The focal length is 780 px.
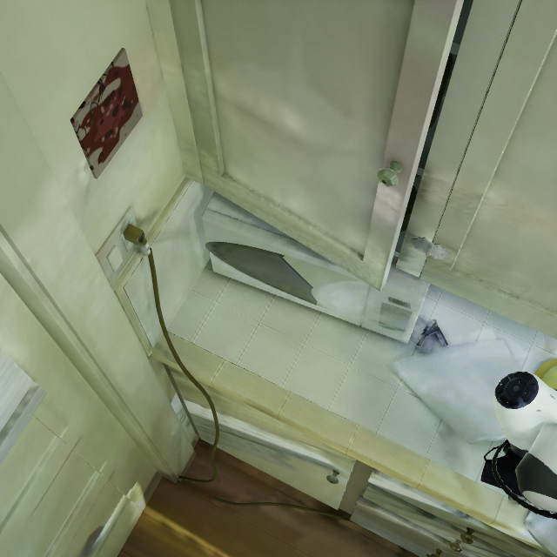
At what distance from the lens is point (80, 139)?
1046 millimetres

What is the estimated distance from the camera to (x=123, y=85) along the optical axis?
3.573ft

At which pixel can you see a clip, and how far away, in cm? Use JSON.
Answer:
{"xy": [426, 336], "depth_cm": 168.9}

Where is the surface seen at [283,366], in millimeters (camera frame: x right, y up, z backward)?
(10, -188, -1672)

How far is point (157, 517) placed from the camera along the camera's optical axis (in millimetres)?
2432

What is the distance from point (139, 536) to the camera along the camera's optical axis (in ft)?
7.904

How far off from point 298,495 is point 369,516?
0.451m

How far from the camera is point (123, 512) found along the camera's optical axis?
2239 millimetres

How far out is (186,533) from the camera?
2.411 m

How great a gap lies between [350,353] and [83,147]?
82.0 centimetres

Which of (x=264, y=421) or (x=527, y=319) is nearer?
(x=527, y=319)

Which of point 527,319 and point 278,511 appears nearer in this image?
point 527,319

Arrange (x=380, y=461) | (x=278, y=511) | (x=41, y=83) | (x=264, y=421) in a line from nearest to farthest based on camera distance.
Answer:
(x=41, y=83) → (x=380, y=461) → (x=264, y=421) → (x=278, y=511)

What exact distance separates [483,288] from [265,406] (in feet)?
1.816

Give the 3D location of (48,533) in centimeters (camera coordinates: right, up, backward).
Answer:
(-51.8, -57.4, -176.4)

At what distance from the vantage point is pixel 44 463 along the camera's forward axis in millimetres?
1546

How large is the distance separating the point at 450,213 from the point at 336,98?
26.9 centimetres

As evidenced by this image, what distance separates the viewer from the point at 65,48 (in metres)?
0.936
